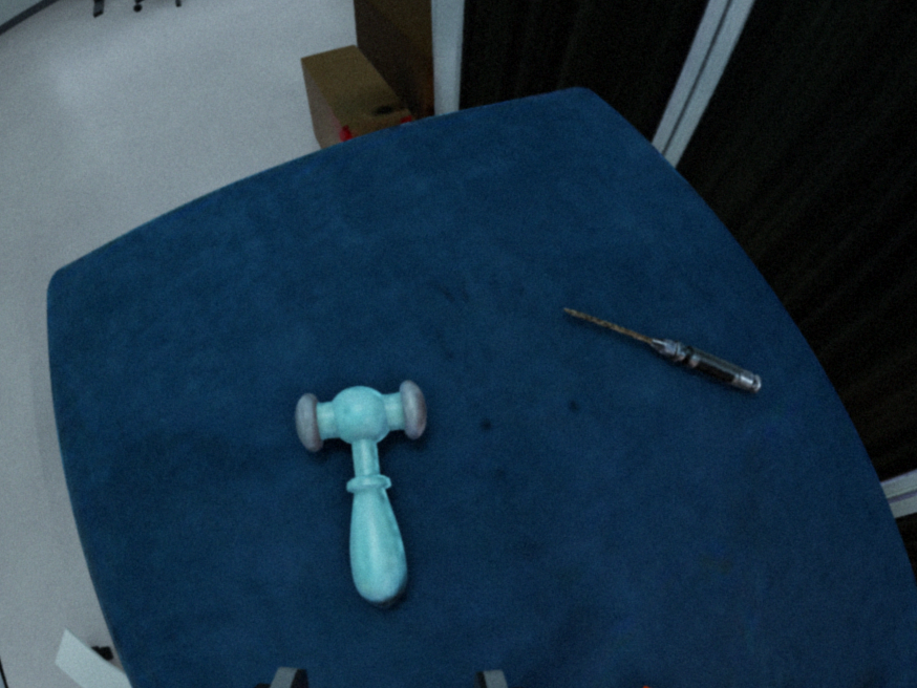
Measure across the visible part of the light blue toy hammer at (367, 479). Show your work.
True size ~ 12.5 cm
Edges: (357, 386), (382, 607)
Size in the image = sqrt((382 - 357)**2 + (607 - 386)**2) = 222 px
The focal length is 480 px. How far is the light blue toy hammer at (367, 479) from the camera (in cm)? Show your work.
Distance = focal length * true size / size in the image = 480 * 12.5 / 222 = 27.0 cm
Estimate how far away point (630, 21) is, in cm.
42.1
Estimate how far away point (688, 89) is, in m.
0.41
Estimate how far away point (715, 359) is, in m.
0.30
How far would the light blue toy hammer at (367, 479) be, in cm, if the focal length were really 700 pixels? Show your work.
Distance = focal length * true size / size in the image = 700 * 12.5 / 222 = 39.4 cm
